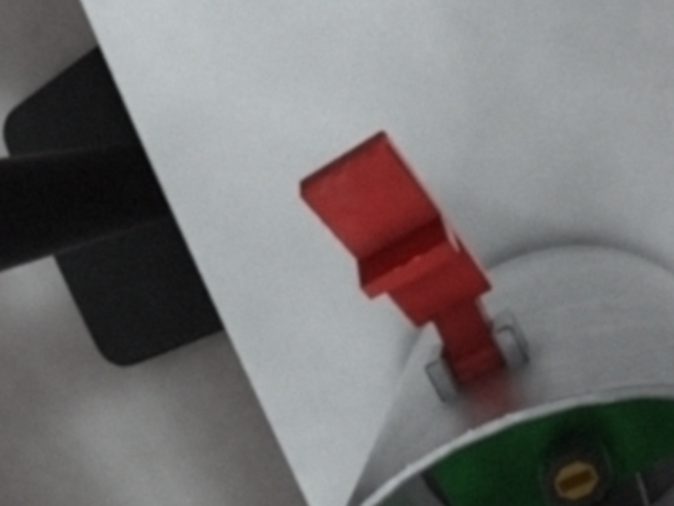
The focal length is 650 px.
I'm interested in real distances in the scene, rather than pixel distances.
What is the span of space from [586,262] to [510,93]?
81 mm

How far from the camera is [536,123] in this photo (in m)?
0.270

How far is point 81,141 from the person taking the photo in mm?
1084

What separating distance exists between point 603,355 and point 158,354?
107.6 centimetres

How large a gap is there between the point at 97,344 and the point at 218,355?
23.3 cm

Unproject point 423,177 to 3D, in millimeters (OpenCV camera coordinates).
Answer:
(39, -33, 287)

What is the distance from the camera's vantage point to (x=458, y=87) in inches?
10.82

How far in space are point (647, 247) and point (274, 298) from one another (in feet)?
0.582

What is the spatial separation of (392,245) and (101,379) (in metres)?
1.247

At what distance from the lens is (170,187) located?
318mm

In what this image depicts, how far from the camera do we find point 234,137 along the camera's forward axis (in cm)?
30.4

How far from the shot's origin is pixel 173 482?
4.198 feet

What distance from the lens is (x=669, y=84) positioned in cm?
25.3

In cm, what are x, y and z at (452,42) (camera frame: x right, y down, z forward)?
(5.3, -9.0, 27.1)

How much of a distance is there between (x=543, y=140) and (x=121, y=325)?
1014 millimetres

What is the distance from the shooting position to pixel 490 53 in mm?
268

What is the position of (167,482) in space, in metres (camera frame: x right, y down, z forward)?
(-0.334, 0.494, 1.284)

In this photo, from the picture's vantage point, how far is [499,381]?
163 millimetres
